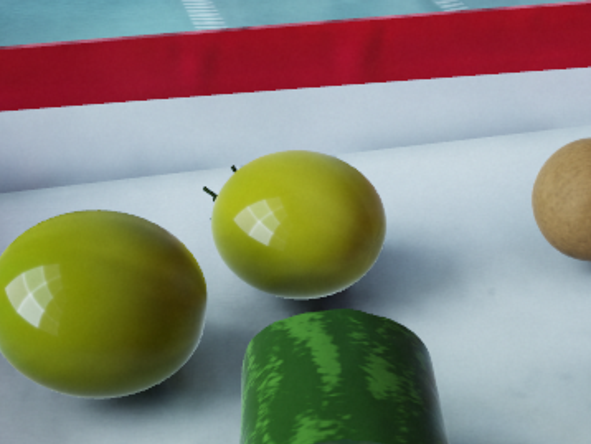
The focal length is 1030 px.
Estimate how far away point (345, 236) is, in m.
0.194
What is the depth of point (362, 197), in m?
0.199
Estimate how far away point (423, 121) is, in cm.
27.4
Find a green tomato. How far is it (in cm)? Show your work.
Location: (73, 307)
Edge pixels: (12, 242), (182, 366)
Size in pixels = √((182 − 12)² + (366 − 242)²) = 210 px
Physical size ≈ 3.4 cm
Distance from the camera = focal length × physical size / size in pixels = 1030 × 3.4 / 210 = 16.7 cm
